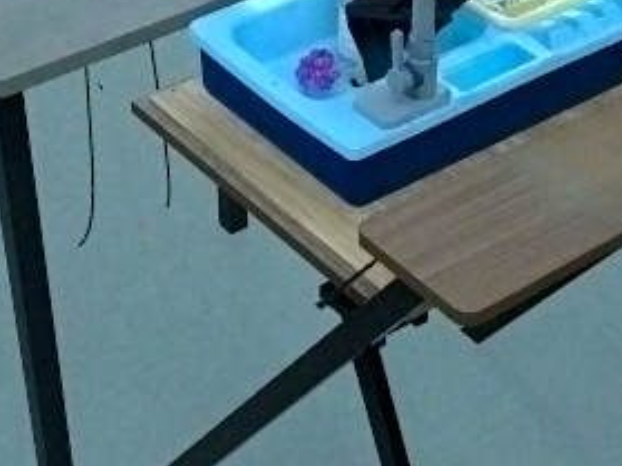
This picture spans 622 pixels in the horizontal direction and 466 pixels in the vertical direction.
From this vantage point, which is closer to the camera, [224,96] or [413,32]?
[413,32]

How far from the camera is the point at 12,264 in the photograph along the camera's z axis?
1949 millimetres

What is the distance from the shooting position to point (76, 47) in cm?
175.0

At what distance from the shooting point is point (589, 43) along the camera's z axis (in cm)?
154.8

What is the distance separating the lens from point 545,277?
1.270 meters

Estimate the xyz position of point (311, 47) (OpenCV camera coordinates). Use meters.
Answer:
(0.000, -0.183, 1.652)

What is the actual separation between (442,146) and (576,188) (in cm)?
17.9

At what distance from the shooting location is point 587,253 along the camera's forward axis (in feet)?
4.237

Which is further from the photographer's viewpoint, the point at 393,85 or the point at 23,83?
the point at 23,83

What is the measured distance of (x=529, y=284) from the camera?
1.262 meters

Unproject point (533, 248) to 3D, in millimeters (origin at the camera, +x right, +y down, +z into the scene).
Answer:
(172, 12, 1295)

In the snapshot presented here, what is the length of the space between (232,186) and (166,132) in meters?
0.112

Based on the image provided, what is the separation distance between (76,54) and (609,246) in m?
0.677

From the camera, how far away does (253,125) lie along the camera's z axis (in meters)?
1.566

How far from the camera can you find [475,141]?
1.526 metres

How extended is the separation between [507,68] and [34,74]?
496mm

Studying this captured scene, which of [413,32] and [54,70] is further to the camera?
[54,70]
